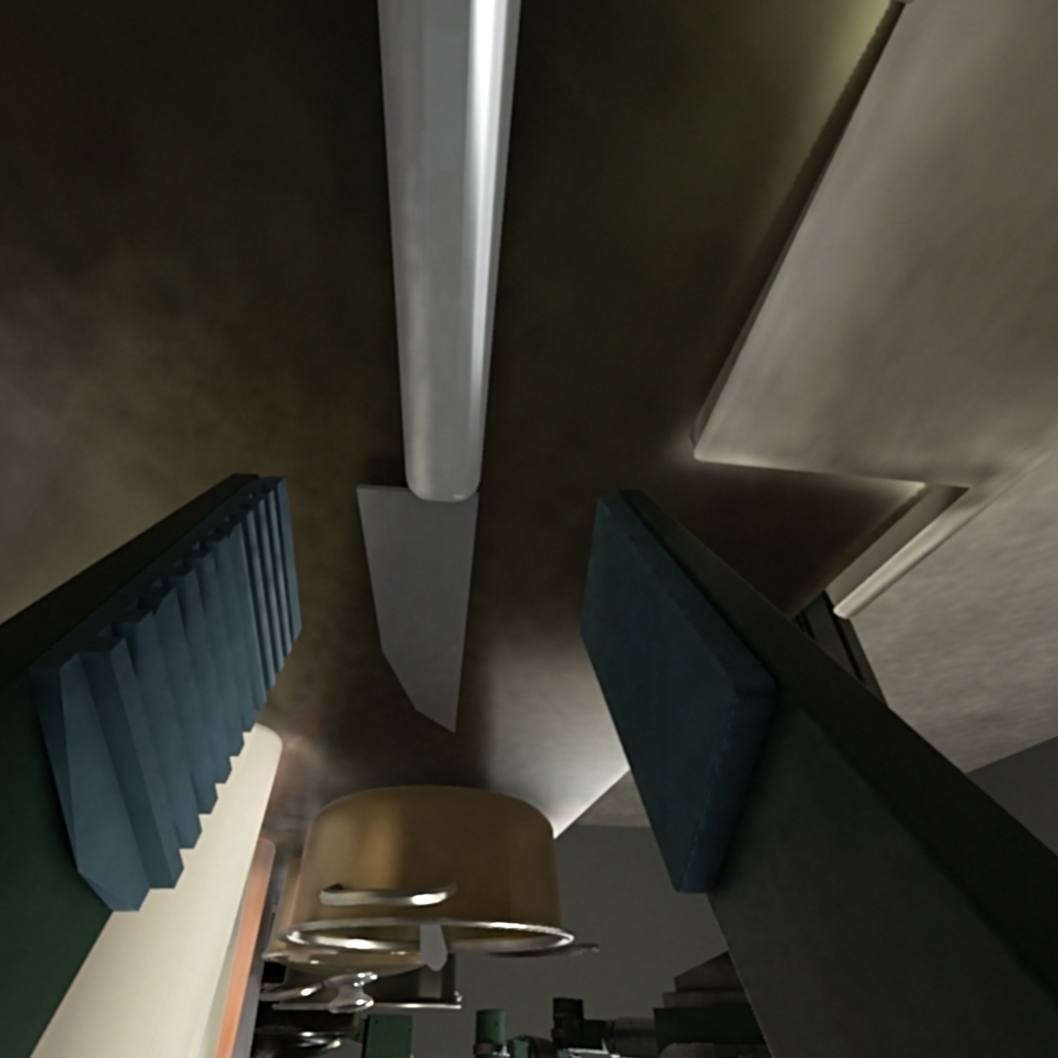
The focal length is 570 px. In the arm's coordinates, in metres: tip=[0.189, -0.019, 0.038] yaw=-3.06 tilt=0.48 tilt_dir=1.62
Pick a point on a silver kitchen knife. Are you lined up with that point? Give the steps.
Silver kitchen knife: pixel (441, 279)
Spot straight below the gripper: (454, 351)
Gap right in the image ≈ -0.003 m
Gap up in the image ≈ 0.014 m
Image right, in the arm's axes = (cos(yaw), sin(yaw)) = (cos(-3.06), sin(-3.06)) = (-0.997, -0.082)
Image up, in the arm's axes = (-sin(yaw), cos(yaw)) = (0.082, -0.997)
Move = gap right × image right + gap up × image up = -0.003 × (-0.997, -0.082) + 0.014 × (0.082, -0.997) = (0.004, -0.014) m
Goal = tip + move = (0.189, -0.019) + (0.004, -0.014) = (0.193, -0.033) m
Distance to move = √(0.004² + (-0.014)²) = 0.015 m
Lined up (within 0.02 m)? 0.015 < 0.02, so yes
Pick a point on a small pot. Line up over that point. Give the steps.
Small pot: pixel (443, 852)
Spot straight below the gripper: (454, 351)
Gap right in the image ≈ 0.000 m
Gap up in the image ≈ -0.325 m
Image right, in the arm's axes = (cos(yaw), sin(yaw)) = (cos(-3.06), sin(-3.06)) = (-0.997, -0.082)
Image up, in the arm's axes = (-sin(yaw), cos(yaw)) = (0.082, -0.997)
Move = gap right × image right + gap up × image up = 0.000 × (-0.997, -0.082) + (-0.325) × (0.082, -0.997) = (-0.027, 0.324) m
Goal = tip + move = (0.189, -0.019) + (-0.027, 0.324) = (0.162, 0.305) m
Distance to move = √((-0.027)² + 0.324²) = 0.325 m
Lined up before moving (within 0.02 m)? 0.325 ≥ 0.02, so no
